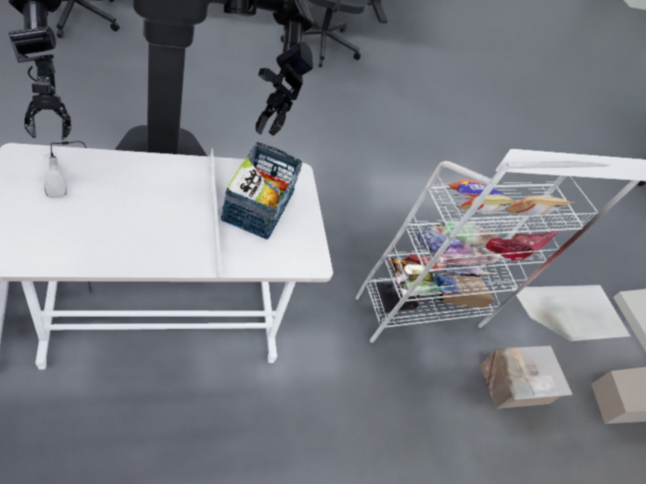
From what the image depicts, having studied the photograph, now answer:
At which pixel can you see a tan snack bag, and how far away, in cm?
[528,206], 210.5 cm

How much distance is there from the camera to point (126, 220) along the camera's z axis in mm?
1980

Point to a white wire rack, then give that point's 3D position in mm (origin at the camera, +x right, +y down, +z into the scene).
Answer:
[545,159], at (746, -278, 1834)

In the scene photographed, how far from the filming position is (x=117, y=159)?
2.14 meters

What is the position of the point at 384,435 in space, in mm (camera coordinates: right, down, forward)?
(280, 889, 2521)

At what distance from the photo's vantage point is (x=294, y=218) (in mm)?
2185

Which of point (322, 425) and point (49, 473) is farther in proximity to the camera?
point (322, 425)

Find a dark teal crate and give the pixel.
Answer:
[247, 219]

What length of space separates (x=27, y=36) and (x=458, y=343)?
2.38 meters

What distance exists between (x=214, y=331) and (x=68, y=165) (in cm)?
101.3

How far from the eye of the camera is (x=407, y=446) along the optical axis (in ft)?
8.25

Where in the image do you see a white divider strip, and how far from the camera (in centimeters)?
(211,179), 219.9 centimeters

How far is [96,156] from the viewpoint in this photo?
6.973ft

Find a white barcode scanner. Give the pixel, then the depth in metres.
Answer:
(52,188), 1.934 metres

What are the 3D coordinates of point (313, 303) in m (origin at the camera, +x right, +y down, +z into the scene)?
(-0.048, 0.323, 2.861)

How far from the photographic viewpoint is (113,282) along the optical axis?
2.65 metres

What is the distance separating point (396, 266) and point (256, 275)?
2.710ft

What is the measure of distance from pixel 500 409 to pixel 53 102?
7.904ft

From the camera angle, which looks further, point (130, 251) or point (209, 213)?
point (209, 213)

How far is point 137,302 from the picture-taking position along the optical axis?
2.62 metres

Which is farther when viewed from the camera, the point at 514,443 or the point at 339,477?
the point at 514,443

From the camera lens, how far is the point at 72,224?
1.91 metres
